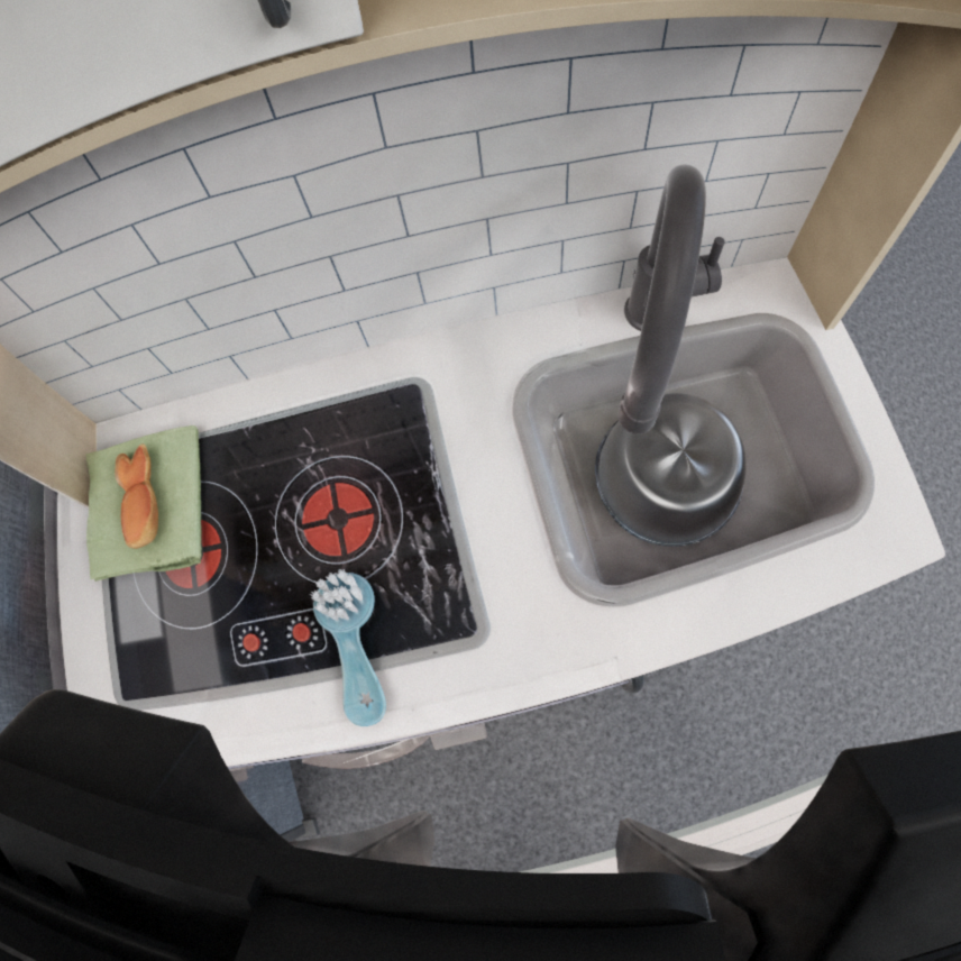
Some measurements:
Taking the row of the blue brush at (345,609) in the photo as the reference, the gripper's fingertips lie below it.
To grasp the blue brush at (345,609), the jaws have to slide left.
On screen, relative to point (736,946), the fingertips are higher.
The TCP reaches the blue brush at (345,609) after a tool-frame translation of 120 mm to the left, 80 mm down and 229 mm forward.
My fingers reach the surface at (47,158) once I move 182 mm to the left, 179 mm up and 94 mm forward.
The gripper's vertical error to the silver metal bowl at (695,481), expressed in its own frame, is 29 mm down.
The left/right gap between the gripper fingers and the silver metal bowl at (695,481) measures 110 mm to the right.
